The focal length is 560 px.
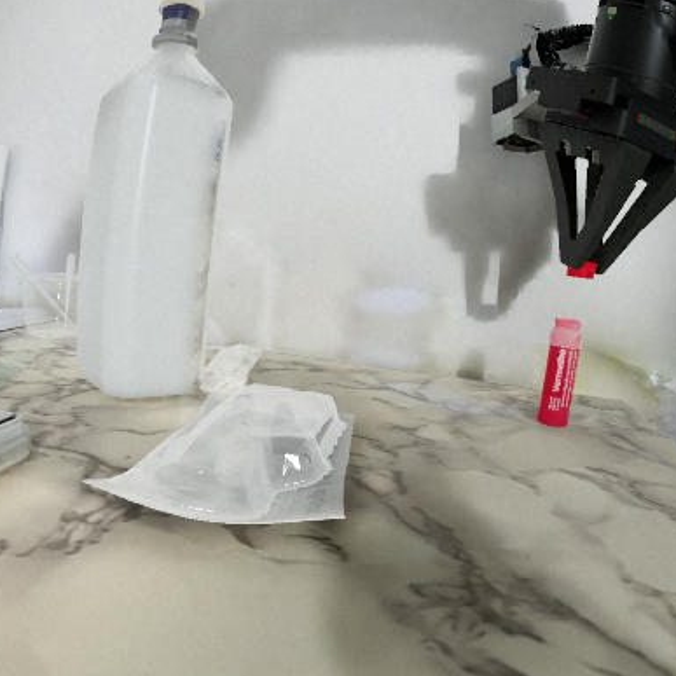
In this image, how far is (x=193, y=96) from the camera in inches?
9.94

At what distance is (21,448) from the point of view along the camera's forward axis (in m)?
0.165

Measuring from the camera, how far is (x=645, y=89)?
9.05 inches

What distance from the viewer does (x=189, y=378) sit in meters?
0.278

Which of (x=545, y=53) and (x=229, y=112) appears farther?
(x=545, y=53)

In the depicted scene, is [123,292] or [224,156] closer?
[123,292]

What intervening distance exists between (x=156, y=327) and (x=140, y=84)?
119 mm

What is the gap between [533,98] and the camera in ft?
0.995

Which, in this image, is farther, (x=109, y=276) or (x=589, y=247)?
(x=589, y=247)

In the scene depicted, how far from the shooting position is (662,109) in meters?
0.227

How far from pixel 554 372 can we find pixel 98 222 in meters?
0.253

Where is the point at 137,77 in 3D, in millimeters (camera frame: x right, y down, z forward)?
(-96, -127, 240)

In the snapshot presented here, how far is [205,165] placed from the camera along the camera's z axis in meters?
0.264

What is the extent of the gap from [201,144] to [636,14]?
229 mm

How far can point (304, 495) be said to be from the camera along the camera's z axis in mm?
167

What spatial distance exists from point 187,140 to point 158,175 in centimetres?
2.4

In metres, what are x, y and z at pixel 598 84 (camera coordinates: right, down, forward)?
(0.118, -0.115, 0.219)
